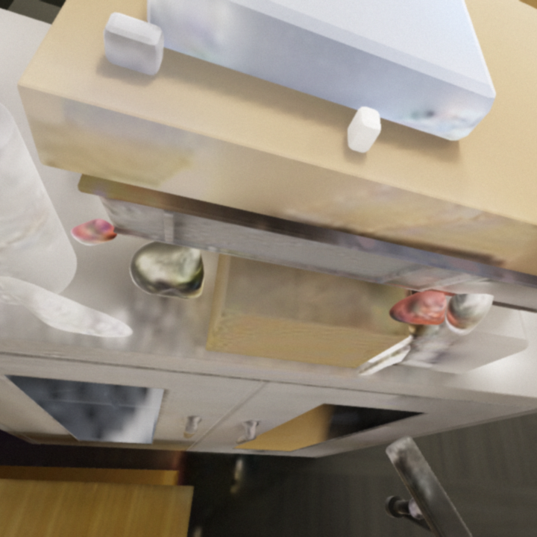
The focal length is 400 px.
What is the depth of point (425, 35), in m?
0.233
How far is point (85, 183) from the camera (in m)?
0.216
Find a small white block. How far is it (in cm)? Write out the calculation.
Pixel: (133, 49)
Opposite edges: (125, 67), (141, 20)
Span in the image = √((141 − 125)² + (67 − 20)²) = 50 px
Actual span ≈ 2.3 cm
Depth = focal length × actual span / span in the image = 400 × 2.3 / 50 = 18.4 cm
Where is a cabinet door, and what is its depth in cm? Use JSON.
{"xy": [176, 423], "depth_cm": 79.9}
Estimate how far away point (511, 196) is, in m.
0.256
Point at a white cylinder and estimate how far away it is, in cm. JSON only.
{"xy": [16, 236], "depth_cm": 31.0}
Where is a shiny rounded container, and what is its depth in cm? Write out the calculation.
Pixel: (178, 266)
Opposite edges: (129, 263), (204, 276)
Span in the image = √((204 − 129)² + (276 − 263)²) = 76 px
Actual span ≈ 7.8 cm
Depth = focal length × actual span / span in the image = 400 × 7.8 / 76 = 41.1 cm
